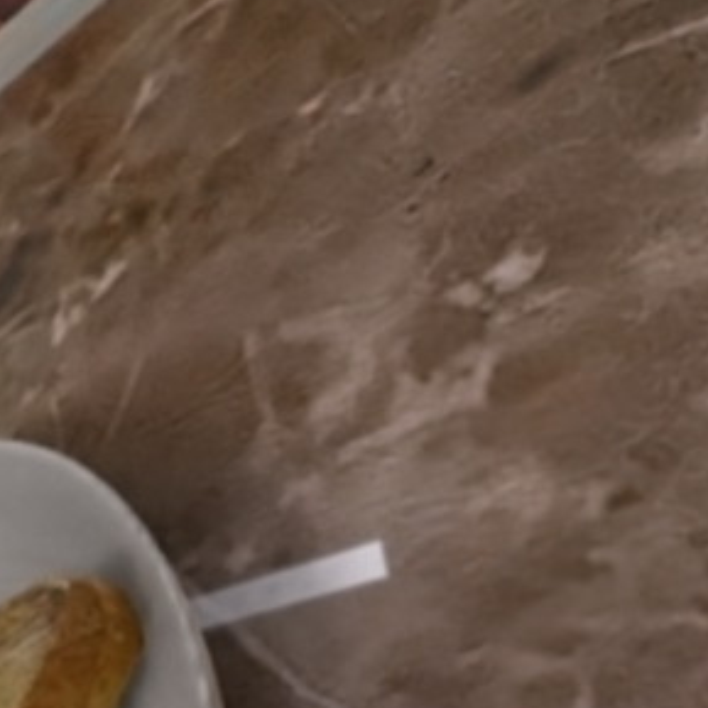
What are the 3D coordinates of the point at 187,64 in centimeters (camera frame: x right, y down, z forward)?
(-7.4, -12.1, 34.6)

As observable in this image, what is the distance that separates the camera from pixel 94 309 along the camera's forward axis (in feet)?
1.00

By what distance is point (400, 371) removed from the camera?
0.23m

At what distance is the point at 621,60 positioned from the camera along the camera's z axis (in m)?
0.24

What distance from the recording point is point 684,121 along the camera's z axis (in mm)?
224

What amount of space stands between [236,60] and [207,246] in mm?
88

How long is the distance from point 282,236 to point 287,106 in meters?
0.06

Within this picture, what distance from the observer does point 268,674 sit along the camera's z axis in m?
0.20

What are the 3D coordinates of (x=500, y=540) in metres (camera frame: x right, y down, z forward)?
(0.035, 0.047, 0.190)

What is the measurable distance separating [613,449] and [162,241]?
18.8 cm

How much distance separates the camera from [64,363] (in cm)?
29.8

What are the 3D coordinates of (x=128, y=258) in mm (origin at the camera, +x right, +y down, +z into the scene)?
(-92, -38, 308)

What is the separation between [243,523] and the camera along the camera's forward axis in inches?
8.87

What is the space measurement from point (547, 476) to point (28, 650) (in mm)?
146

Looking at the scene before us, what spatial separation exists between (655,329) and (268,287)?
121 millimetres

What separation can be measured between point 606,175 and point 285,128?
0.396ft

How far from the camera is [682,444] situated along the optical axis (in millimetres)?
184

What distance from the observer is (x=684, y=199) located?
0.700ft

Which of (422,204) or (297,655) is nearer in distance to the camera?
(297,655)
